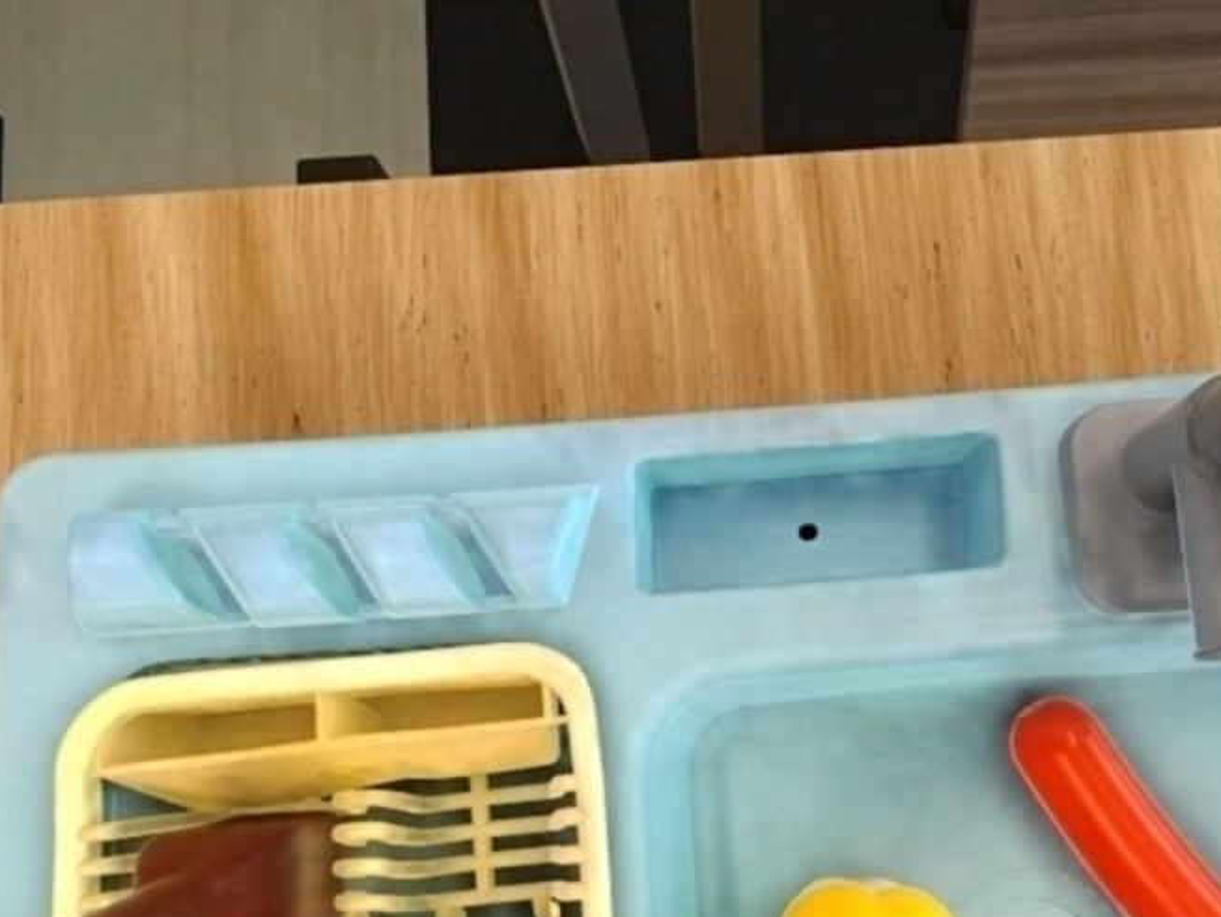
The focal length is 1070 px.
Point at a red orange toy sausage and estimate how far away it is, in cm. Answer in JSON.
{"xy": [1057, 770], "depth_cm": 29.2}
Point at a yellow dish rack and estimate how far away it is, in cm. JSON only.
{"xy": [139, 723], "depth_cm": 27.2}
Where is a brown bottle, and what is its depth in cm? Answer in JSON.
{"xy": [280, 904], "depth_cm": 24.7}
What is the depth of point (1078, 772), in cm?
29.0
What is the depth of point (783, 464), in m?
0.293
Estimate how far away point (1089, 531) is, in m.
0.261
